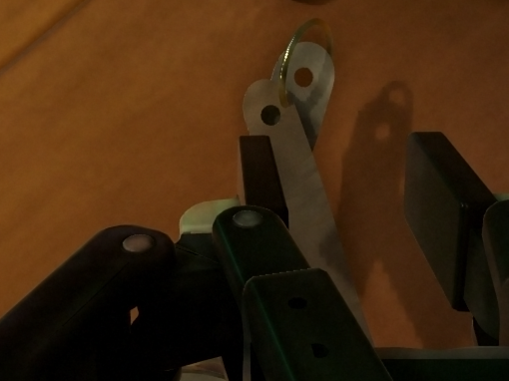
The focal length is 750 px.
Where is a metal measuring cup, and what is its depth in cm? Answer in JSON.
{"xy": [313, 116], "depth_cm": 20.5}
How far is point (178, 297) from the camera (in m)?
0.12
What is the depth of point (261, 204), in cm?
13.1
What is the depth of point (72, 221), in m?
0.23
